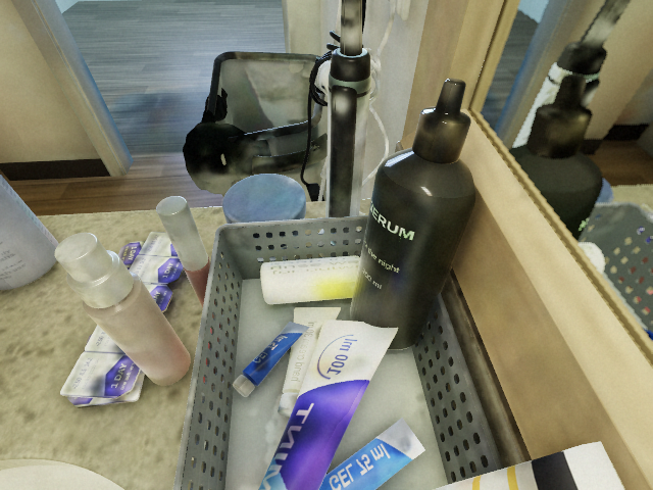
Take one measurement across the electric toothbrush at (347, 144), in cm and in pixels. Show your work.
Physical size ≈ 2.6 cm
Edge pixels: (327, 144), (366, 145)
Apparent size = √((366 − 327)² + (145 − 144)²) = 39 px
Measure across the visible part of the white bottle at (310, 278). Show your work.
Physical size ≈ 3.2 cm
Edge pixels: (309, 259), (312, 300)
Apparent size = √((312 − 309)² + (300 − 259)²) = 41 px
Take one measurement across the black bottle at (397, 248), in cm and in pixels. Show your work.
Physical size ≈ 5.4 cm
Edge pixels: (363, 241), (454, 260)
Apparent size = √((454 − 363)² + (260 − 241)²) = 93 px
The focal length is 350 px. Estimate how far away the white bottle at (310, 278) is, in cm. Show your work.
Depth = focal length × physical size ÷ apparent size = 350 × 3.2 ÷ 41 = 27.3 cm
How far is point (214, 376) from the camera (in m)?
0.211
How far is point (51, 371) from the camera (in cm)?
24.8
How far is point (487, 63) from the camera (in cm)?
18.9
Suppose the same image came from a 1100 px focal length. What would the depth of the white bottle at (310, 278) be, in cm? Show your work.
Depth = focal length × physical size ÷ apparent size = 1100 × 3.2 ÷ 41 = 85.9 cm
